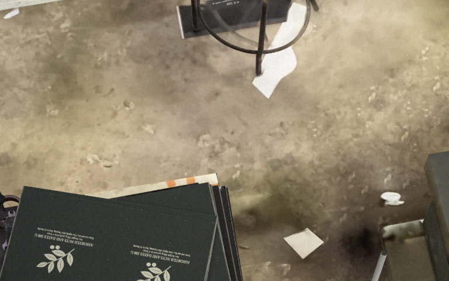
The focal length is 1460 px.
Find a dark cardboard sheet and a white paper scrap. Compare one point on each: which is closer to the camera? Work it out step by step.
Dark cardboard sheet: pixel (139, 206), depth ≈ 408.1 cm
White paper scrap: pixel (304, 237), depth ≈ 499.5 cm
Compare the depths: 408.1 < 499.5
Closer: dark cardboard sheet
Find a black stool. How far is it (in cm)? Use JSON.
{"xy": [264, 14], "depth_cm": 492.2}
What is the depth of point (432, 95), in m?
5.228
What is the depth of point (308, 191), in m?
5.068
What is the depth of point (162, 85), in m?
5.229
